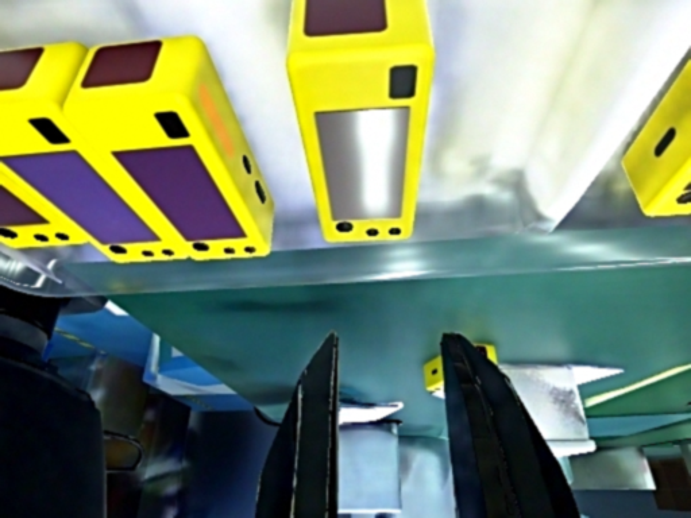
Question: What depth does the camera see the surface at column 551, row 157 at? (Unit: millimeters) Answer in JSON.
Answer: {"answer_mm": 108}

Question: Which is more close to camera, the surface at column 88, row 409 or the surface at column 452, row 176? Answer in JSON.
Answer: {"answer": "surface at column 452, row 176"}

Question: Could you estimate how far the surface at column 20, row 185 is from the camera? (Unit: millimeters) Answer in JSON.
Answer: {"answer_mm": 98}

